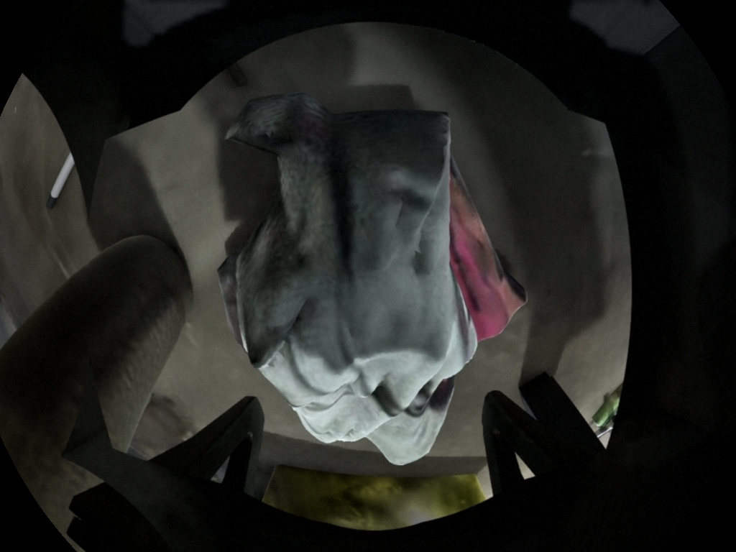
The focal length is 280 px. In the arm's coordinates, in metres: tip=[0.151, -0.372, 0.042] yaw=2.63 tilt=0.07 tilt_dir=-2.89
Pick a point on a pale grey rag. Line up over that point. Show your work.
Pale grey rag: at (323, 260)
Spot straight below the gripper: (368, 362)
Error right in the image: about -0.015 m
Error up in the image: about 0.052 m
Image right, in the arm's axes = (cos(yaw), sin(yaw)) = (cos(2.63), sin(2.63)) = (-0.872, 0.490)
Image up, in the arm's axes = (-sin(yaw), cos(yaw)) = (-0.490, -0.872)
Move = error right * image right + error up * image up = -0.015 * (-0.872, 0.490) + 0.052 * (-0.490, -0.872) = (-0.012, -0.053) m
Goal = tip + move = (0.151, -0.372) + (-0.012, -0.053) = (0.139, -0.425) m
Distance to move = sqrt((-0.012)^2 + (-0.053)^2) = 0.054 m
Lined up to begin with (within 0.02 m)? 0.054 >= 0.02, so no
